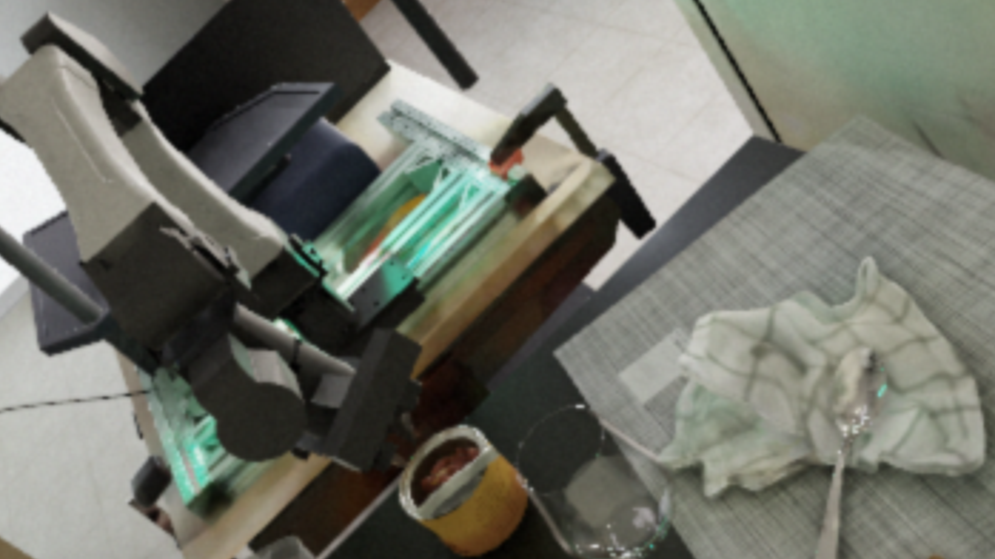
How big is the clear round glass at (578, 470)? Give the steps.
Physical span ~ 11.5 cm
Opposite edges: (533, 425), (655, 547)
Span in the image = sqrt((655 - 533)**2 + (547 - 425)**2) = 173 px
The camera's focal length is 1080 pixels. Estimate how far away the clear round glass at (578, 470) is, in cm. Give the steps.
Depth = focal length * physical span / span in the image = 1080 * 11.5 / 173 = 71.8 cm
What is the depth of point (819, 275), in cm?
82.0
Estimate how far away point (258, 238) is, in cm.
98.9
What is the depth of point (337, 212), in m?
1.344
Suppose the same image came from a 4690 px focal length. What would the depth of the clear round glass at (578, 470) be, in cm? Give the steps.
Depth = focal length * physical span / span in the image = 4690 * 11.5 / 173 = 311.8 cm
